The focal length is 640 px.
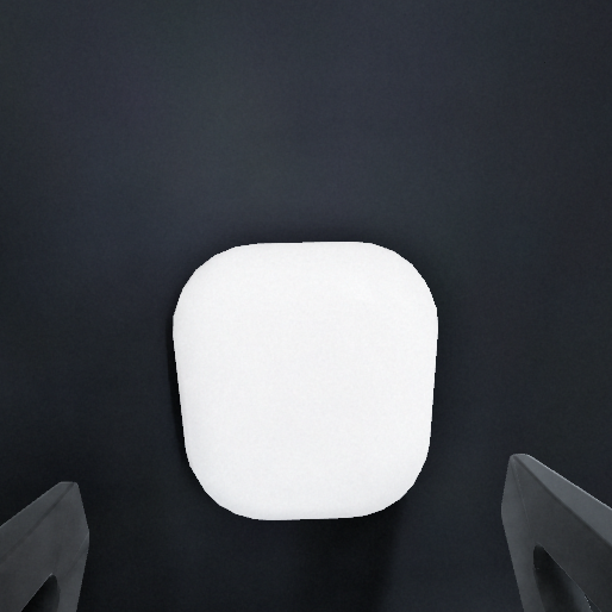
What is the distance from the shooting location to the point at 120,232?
12.9 cm

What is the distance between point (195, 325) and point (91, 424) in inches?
1.89

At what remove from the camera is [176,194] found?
12.6 centimetres

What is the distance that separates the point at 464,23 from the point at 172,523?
13.0 cm

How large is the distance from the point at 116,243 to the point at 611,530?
0.100m

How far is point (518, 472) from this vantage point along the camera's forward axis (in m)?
0.105

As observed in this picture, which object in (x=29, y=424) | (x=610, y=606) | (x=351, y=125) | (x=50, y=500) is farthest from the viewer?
(x=29, y=424)

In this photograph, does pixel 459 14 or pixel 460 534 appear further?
pixel 460 534

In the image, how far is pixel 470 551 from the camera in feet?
0.546

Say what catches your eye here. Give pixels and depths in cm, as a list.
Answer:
- small white case [294, 428]: 12.5 cm

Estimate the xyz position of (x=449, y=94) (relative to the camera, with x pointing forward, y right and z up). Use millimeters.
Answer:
(119, 27, 40)

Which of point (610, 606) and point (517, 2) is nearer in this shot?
point (610, 606)

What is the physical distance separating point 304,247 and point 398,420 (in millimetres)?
38

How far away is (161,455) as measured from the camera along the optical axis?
15.1 cm

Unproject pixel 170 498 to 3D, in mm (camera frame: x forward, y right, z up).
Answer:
(157, -33, -47)

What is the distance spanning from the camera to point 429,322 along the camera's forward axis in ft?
0.392

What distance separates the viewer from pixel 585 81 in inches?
4.68

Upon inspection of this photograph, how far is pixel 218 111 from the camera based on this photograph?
119mm
